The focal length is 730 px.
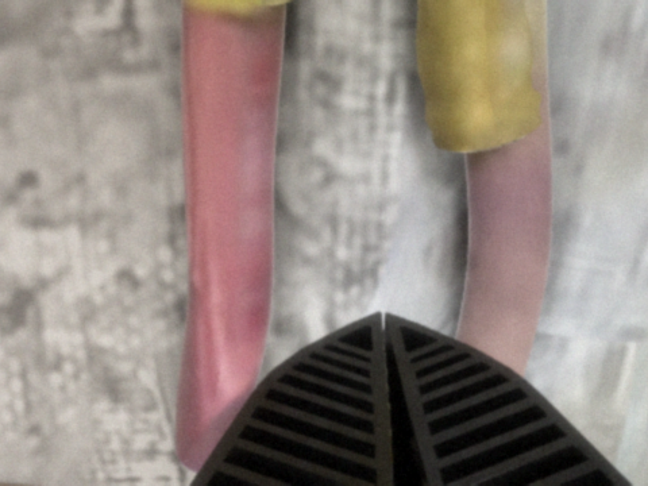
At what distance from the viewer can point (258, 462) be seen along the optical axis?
76 millimetres

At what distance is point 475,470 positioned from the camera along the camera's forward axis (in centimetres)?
7.8

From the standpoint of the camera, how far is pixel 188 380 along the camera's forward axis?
0.126 metres

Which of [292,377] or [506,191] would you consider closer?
[292,377]

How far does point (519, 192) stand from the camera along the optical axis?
0.364ft

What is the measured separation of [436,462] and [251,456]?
0.063 feet

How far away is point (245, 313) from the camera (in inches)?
4.64

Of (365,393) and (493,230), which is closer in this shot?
(365,393)

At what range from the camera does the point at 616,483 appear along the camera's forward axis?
0.074 m

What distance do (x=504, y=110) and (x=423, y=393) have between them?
42 mm

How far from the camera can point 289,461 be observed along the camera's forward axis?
2.95 inches

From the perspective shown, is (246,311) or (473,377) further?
(246,311)

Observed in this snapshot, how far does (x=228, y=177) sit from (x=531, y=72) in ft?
0.149

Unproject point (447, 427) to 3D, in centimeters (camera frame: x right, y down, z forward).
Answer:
(1.4, 2.1, 8.3)

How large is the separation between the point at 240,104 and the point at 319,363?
1.50 inches

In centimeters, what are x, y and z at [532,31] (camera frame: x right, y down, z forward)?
(2.9, -2.9, 10.2)

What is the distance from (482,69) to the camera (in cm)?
10.0

